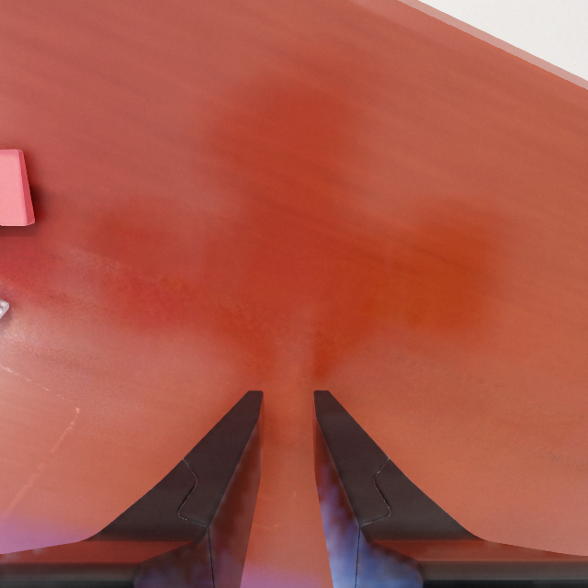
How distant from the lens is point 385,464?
0.263 feet

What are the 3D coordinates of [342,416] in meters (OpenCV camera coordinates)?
(0.011, 0.028, 0.099)

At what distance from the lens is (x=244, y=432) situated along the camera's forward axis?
9.2 centimetres

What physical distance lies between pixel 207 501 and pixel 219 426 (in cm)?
2.5

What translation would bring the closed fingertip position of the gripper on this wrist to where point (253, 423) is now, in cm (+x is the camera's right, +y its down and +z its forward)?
(-0.8, -0.2, -2.1)

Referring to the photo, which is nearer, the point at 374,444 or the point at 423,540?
the point at 423,540

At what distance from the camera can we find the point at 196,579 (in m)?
0.06

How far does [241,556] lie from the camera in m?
0.09

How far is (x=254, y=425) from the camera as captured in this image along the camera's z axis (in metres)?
0.10

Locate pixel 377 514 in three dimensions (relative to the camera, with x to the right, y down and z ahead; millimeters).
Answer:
(13, 34, 67)

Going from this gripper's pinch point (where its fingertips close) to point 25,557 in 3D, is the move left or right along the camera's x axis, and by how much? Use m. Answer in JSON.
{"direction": "left", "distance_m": 0.028}

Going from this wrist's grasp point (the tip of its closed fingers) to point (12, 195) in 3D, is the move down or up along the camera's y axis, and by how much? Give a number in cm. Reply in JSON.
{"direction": "up", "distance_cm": 5.4}

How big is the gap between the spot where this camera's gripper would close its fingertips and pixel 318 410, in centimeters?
1.7

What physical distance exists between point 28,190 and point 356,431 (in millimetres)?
95

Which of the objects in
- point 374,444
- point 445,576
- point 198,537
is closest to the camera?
point 445,576

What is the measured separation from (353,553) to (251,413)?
39 millimetres

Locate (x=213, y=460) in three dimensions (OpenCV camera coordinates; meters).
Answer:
(-0.015, 0.031, 0.081)

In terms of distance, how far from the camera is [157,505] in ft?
0.23

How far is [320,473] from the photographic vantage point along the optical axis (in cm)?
9.8

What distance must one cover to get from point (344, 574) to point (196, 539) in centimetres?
3.2

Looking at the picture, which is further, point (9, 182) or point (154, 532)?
point (9, 182)

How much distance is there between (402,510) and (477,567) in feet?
0.09

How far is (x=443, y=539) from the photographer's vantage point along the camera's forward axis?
0.199 feet

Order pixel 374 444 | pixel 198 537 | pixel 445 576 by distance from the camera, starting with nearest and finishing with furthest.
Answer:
pixel 445 576 < pixel 198 537 < pixel 374 444

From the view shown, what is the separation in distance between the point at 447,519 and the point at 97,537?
51mm

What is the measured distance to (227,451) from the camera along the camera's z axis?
85 mm

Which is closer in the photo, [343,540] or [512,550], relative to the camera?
[512,550]
